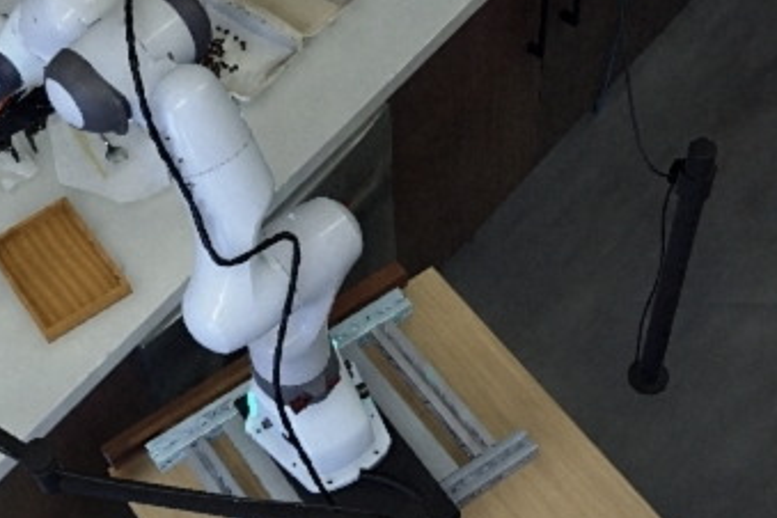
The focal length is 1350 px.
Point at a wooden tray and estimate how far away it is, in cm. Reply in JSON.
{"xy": [79, 278], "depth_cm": 208.7}
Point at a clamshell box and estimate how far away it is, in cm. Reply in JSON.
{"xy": [271, 5], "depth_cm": 234.5}
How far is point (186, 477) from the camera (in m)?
2.00
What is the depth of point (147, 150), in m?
2.21
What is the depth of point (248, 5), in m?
2.30
